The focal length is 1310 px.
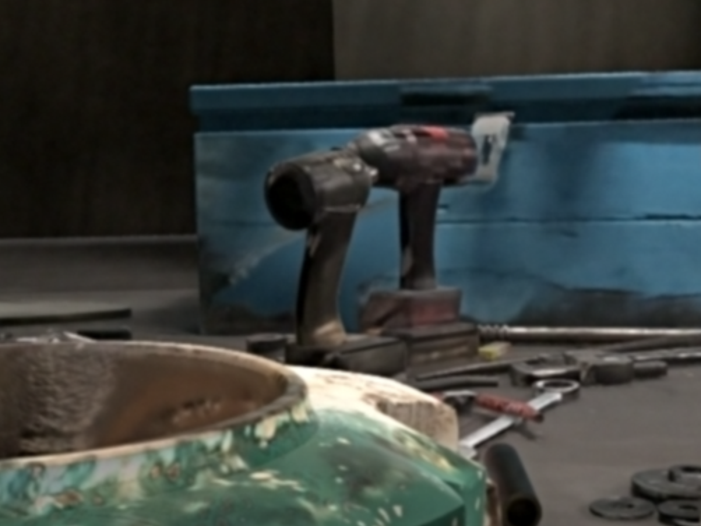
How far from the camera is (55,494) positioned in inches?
19.49

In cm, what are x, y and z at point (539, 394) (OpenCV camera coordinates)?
(19.7, 13.7, 135.7)

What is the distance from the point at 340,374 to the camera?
79.7 centimetres

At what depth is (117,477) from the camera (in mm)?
506

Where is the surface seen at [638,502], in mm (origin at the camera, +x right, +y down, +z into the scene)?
(215, 179, 965)

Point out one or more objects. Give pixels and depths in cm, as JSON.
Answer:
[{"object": "pipe wrench", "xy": [567, 369], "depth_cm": 142.5}]

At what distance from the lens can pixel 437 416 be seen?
2.614 feet

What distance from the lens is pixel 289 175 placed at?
131.0 cm

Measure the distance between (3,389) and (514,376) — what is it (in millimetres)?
782

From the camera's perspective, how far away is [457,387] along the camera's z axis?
1.430m

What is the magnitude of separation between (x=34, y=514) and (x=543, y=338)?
4.051 ft

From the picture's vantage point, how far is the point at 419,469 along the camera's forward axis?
608mm

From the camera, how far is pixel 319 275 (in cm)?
133.0
